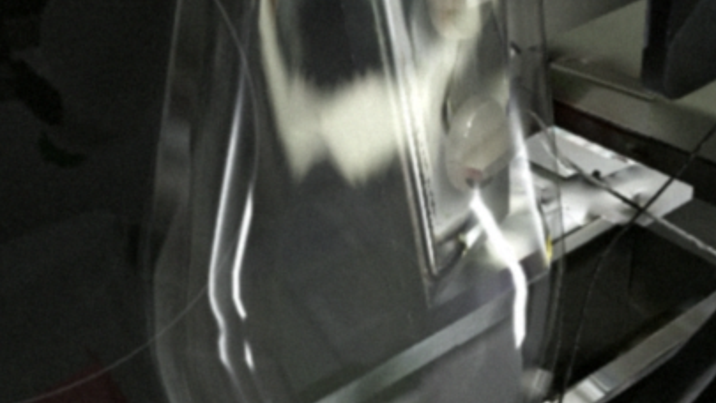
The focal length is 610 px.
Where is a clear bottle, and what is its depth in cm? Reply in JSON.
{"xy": [306, 380], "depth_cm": 9.6}
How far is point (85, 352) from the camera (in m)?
0.247
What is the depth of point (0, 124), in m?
0.196
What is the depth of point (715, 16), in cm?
41.2
